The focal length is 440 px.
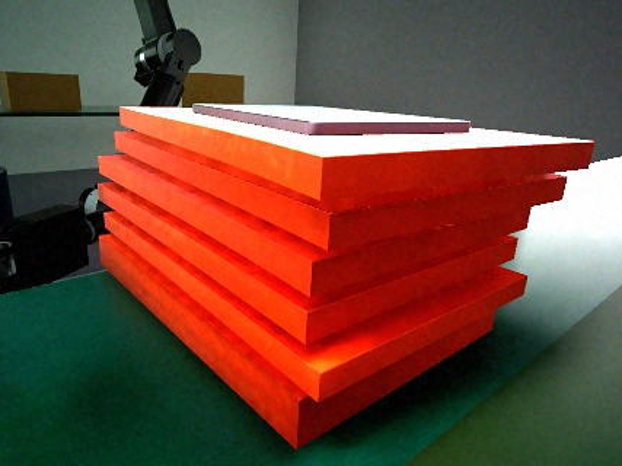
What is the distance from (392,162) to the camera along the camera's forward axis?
0.805 feet

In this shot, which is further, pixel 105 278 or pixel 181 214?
pixel 105 278

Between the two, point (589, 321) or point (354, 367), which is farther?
point (589, 321)

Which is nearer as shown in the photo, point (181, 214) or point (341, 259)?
point (341, 259)

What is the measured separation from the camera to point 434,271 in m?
0.36

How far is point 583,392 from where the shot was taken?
393 millimetres

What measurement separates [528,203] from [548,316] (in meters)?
0.21

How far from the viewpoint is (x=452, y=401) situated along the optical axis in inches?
14.42

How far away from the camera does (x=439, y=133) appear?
366 millimetres

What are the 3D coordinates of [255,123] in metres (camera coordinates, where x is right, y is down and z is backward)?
(-0.046, -0.091, -0.366)

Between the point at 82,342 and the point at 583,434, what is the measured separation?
0.43 meters

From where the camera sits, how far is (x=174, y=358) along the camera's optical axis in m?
0.39

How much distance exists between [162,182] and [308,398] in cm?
25.9

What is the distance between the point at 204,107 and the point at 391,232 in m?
0.28

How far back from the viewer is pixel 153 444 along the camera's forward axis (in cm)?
29.9

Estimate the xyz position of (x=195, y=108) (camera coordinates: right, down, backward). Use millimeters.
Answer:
(-126, -137, -482)

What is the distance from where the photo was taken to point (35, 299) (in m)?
0.48
